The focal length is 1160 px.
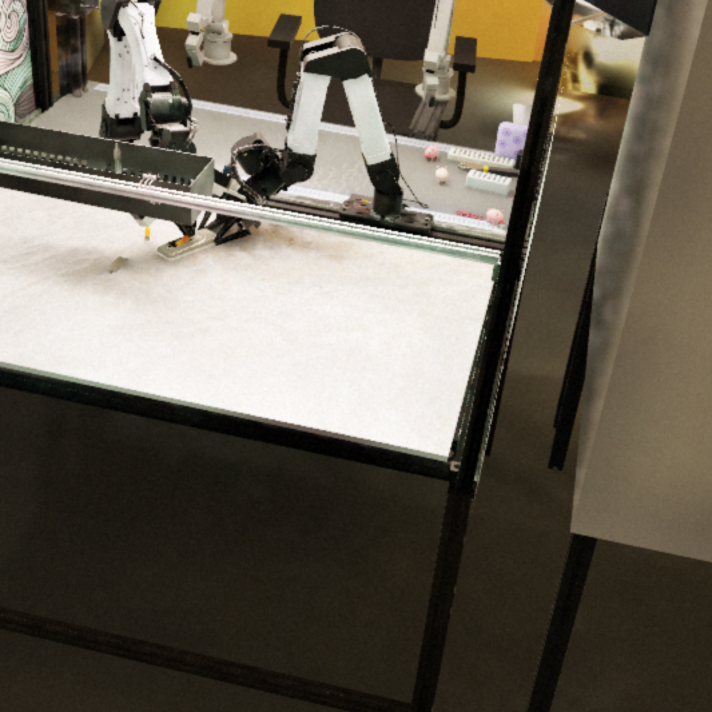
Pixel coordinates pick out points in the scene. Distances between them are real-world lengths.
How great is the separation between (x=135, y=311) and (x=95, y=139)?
40.0 cm

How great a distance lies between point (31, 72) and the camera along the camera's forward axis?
9.198 feet

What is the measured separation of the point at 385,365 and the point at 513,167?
94.5cm

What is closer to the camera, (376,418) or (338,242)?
(376,418)

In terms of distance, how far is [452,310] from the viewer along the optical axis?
7.397 feet

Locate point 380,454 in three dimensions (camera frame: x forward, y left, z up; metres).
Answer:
(1.900, -0.039, -0.161)

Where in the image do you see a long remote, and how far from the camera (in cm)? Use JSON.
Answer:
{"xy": [454, 155], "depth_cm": 281.6}

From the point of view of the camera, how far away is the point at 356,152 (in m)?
2.814

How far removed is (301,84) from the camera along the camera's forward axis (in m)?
2.317

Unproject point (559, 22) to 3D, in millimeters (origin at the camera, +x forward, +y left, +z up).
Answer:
(1447, -253, 416)

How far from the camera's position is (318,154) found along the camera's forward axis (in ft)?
9.147

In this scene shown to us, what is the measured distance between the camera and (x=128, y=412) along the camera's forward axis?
1.976 meters

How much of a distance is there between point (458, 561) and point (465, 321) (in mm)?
497

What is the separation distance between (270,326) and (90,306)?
0.333m

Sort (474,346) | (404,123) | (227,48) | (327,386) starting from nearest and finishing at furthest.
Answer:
(327,386)
(474,346)
(227,48)
(404,123)

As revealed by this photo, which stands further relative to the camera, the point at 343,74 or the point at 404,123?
the point at 404,123

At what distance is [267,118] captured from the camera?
2.940m

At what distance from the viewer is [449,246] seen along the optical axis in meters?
1.654
